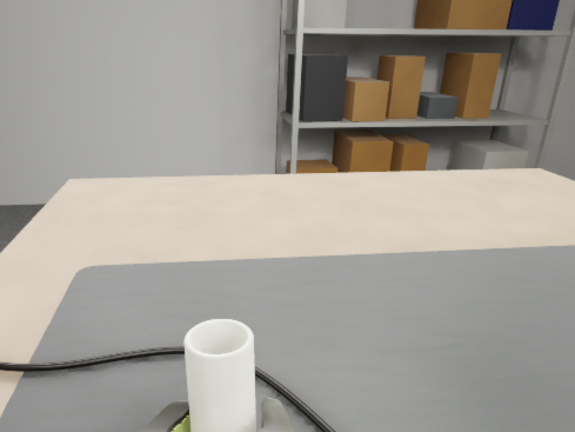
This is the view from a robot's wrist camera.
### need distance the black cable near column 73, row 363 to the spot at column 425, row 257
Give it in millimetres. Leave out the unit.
300

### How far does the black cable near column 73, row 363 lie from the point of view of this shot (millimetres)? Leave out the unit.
241

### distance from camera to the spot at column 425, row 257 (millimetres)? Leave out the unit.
404

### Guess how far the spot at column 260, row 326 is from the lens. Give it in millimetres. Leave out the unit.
293

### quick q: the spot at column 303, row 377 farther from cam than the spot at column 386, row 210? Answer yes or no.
No

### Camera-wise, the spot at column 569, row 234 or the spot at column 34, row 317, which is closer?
spot at column 34, row 317

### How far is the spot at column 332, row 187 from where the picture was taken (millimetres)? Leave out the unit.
591

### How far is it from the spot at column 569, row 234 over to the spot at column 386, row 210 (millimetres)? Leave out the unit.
180

